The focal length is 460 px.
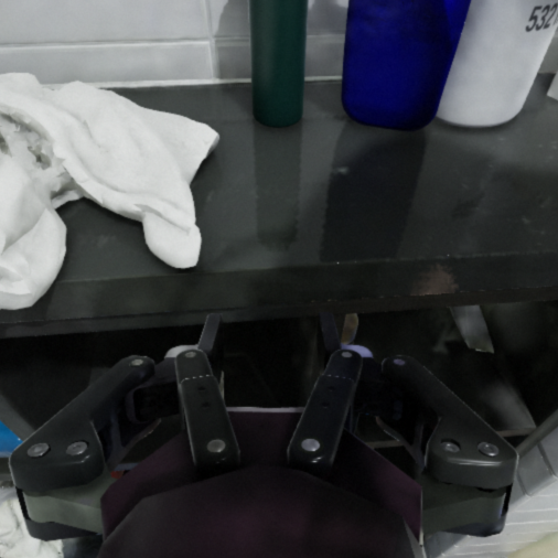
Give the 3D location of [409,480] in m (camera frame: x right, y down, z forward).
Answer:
(0.034, 0.053, 0.121)

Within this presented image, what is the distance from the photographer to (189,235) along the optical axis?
240 mm

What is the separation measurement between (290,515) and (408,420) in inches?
4.16

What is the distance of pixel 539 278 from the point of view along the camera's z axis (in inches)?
11.19

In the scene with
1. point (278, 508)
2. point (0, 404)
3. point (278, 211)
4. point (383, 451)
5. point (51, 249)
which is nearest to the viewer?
point (278, 508)

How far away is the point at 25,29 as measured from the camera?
0.347 meters

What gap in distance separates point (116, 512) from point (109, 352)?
18.67 inches

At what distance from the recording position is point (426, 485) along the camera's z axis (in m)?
0.127

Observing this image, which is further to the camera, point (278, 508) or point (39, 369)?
point (39, 369)

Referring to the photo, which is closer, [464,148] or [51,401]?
[464,148]

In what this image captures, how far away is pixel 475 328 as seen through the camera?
1.828 ft

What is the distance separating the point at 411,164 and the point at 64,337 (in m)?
0.370

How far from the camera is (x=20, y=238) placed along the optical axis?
235 millimetres

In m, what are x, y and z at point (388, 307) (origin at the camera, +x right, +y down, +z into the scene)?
(0.072, 0.018, 0.302)

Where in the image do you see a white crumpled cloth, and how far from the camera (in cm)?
(121, 158), 26.8 cm

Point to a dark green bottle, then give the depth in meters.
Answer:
(268,62), 0.308 meters

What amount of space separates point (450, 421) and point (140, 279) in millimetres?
176

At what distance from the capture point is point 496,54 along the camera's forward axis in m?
0.303

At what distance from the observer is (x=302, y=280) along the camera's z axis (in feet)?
0.872
